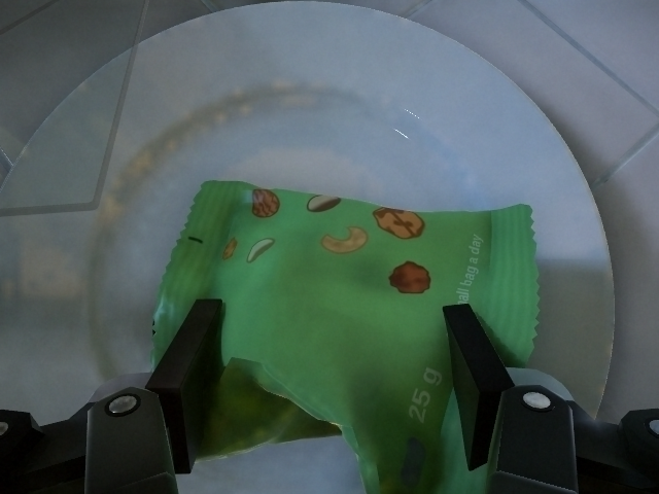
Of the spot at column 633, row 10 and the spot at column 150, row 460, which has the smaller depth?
the spot at column 150, row 460
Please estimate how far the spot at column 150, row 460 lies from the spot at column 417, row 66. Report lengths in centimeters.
approximately 16.5 centimeters
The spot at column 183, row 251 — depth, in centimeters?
approximately 13.8 centimeters
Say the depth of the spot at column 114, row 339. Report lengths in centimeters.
approximately 16.7 centimeters
